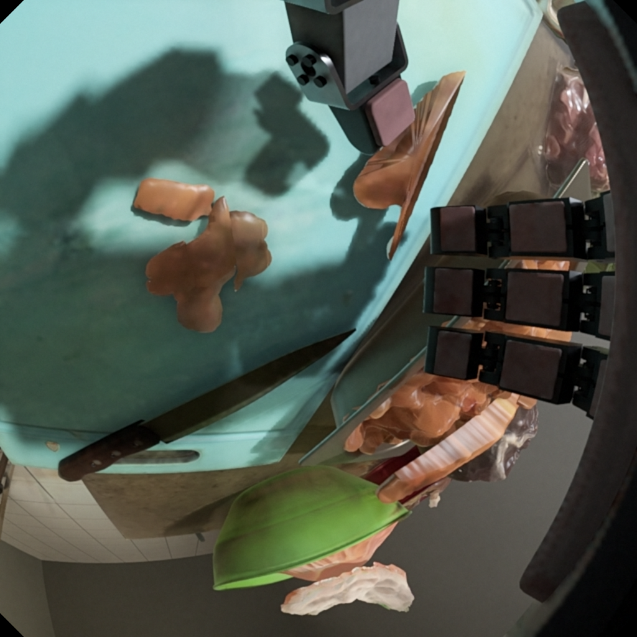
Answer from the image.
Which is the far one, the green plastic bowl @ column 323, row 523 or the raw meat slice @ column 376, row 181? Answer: the green plastic bowl
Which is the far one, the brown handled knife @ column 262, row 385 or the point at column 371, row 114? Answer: the brown handled knife @ column 262, row 385
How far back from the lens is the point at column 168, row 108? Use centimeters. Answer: 8.9 centimeters
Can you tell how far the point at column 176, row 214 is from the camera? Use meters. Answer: 0.112 meters
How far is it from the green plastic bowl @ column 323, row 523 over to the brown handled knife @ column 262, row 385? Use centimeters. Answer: 19.7 centimeters
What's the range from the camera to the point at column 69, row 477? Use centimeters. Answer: 17.6 centimeters
